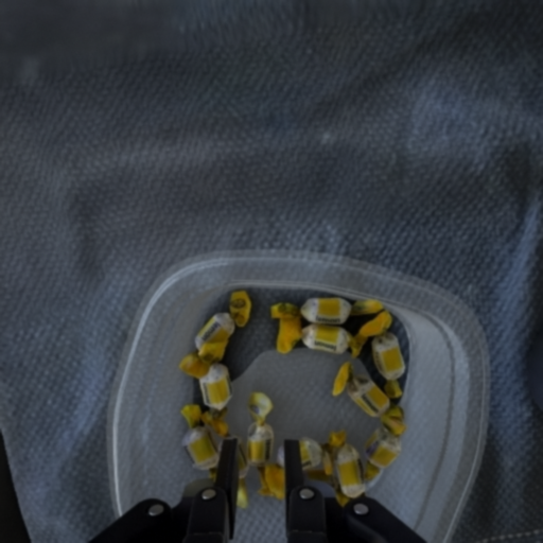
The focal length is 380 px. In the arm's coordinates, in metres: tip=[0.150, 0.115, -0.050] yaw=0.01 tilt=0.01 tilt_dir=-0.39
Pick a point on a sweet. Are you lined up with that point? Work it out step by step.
Sweet: pixel (261, 434)
Going straight down, the gripper lands at: (262, 417)
Error right in the picture ≈ 0.000 m
Error up in the picture ≈ -0.009 m
Picture right, in the arm's axes = (cos(yaw), sin(yaw)) = (cos(0.01), sin(0.01)) = (1.000, 0.010)
Picture up, in the arm's axes = (-sin(yaw), cos(yaw)) = (-0.010, 1.000)
Move = error right · picture right + error up · picture up = 0.000 · (1.000, 0.010) + (-0.009) · (-0.010, 1.000) = (0.000, -0.009) m
New position = tip + move = (0.150, 0.115) + (0.000, -0.009) = (0.150, 0.106) m
Length of the move = √(0.000² + (-0.009)²) = 0.009 m
Lined up (within 0.02 m)? 0.009 < 0.02, so yes
